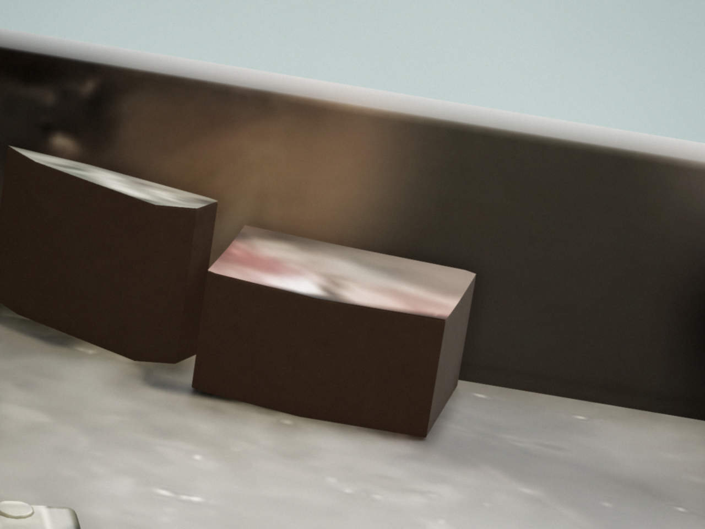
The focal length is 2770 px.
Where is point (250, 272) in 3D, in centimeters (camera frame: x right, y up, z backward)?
(-2.1, -0.2, -57.4)

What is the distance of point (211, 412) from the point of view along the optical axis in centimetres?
57.0

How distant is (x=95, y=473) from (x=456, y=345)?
3.69 inches

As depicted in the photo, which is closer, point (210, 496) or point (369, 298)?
point (210, 496)

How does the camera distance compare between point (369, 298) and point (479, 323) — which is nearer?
point (369, 298)

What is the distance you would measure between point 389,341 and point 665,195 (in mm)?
73

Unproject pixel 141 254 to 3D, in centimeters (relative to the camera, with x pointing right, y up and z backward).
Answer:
(-4.4, 0.2, -58.3)

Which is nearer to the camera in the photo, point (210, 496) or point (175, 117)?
point (210, 496)

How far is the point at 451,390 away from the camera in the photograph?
1.954 ft

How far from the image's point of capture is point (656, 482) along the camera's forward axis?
0.570 meters

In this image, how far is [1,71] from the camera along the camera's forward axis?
0.599m

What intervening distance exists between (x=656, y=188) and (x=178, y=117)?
10.4cm

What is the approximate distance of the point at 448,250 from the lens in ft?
1.981

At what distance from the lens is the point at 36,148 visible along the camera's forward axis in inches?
23.77

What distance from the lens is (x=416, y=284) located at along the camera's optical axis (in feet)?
1.913

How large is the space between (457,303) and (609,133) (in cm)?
5.8

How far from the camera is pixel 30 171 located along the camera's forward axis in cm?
59.6
